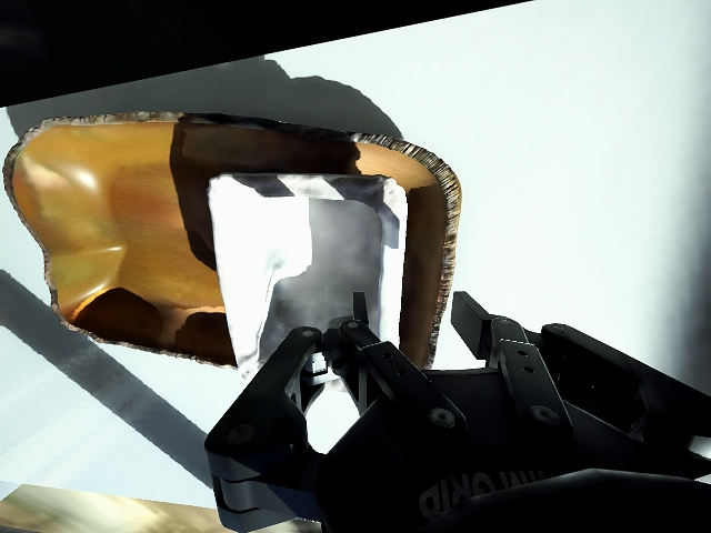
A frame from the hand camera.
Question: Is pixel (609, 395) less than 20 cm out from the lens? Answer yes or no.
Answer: yes

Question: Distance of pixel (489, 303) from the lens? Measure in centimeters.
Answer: That's 30.5 cm.

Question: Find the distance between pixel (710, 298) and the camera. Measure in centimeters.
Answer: Estimated at 26.8 cm.

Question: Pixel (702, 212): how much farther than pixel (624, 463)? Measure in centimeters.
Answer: My estimate is 18.6 cm.

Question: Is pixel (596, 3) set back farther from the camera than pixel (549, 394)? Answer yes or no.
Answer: yes

